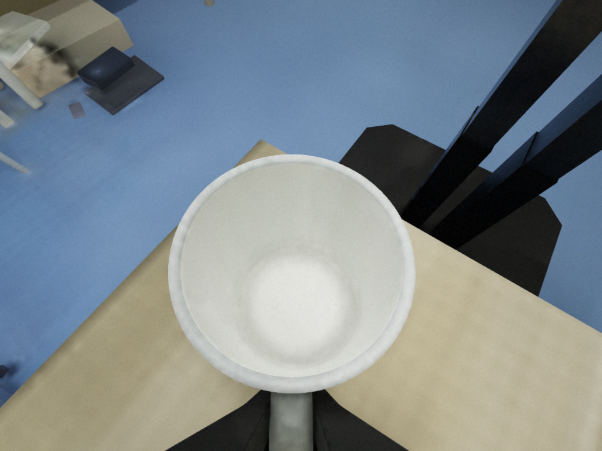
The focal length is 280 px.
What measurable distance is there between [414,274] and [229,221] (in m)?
0.077

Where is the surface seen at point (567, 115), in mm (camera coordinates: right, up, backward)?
(343, 141, -356)

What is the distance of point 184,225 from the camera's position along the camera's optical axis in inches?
3.66

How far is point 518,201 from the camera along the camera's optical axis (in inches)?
17.53

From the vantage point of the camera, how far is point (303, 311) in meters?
0.162

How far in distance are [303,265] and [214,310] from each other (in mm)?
71

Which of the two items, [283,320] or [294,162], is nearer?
[294,162]

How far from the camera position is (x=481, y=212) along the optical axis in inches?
19.97

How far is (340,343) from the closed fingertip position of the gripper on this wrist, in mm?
45

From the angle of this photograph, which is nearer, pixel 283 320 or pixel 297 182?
pixel 297 182

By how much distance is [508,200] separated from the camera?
17.92 inches

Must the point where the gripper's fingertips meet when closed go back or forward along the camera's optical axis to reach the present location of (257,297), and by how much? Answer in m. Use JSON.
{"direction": "forward", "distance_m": 0.054}

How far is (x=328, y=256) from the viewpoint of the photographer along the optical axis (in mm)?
172

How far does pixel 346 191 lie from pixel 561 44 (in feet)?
1.134

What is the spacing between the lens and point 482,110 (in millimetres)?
374

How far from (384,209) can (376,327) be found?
41mm

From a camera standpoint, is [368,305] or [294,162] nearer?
[294,162]

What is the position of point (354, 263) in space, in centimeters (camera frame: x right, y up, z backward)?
(2.9, -2.1, -15.1)

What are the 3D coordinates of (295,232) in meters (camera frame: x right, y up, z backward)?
(-0.003, -0.004, -0.162)

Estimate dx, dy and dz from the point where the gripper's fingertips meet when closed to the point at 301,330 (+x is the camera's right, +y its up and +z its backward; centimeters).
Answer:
(0.3, 0.9, -4.5)

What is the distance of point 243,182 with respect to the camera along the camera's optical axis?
10.8 cm

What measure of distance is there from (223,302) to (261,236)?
4.1cm

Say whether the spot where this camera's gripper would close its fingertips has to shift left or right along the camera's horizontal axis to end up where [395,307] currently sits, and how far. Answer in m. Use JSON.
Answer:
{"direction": "right", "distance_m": 0.031}

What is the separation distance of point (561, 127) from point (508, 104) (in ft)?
0.244

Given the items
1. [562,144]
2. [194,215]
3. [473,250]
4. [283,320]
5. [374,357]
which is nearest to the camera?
[374,357]

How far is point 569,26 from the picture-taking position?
26.8 cm

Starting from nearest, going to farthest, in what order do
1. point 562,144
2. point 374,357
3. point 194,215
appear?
1. point 374,357
2. point 194,215
3. point 562,144
